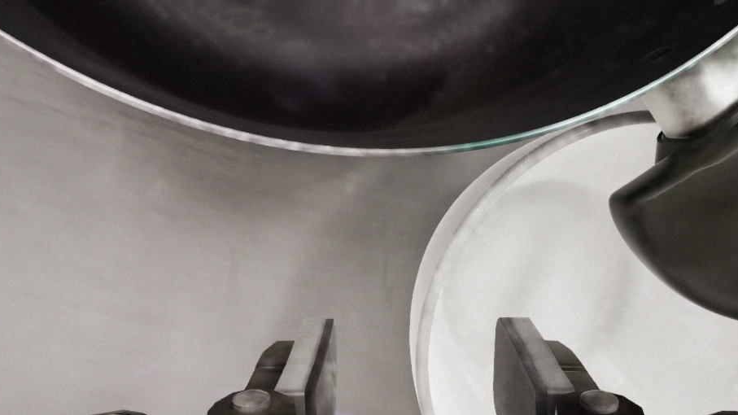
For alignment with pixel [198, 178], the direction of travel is left.
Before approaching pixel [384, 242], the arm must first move 8 millimetres left and 2 millimetres up.
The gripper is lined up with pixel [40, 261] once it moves 124 millimetres left and 1 millimetre up.
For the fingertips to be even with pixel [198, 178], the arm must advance 91 millimetres.
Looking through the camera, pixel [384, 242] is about 236 millimetres away.
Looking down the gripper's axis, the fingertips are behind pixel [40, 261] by 79 millimetres.
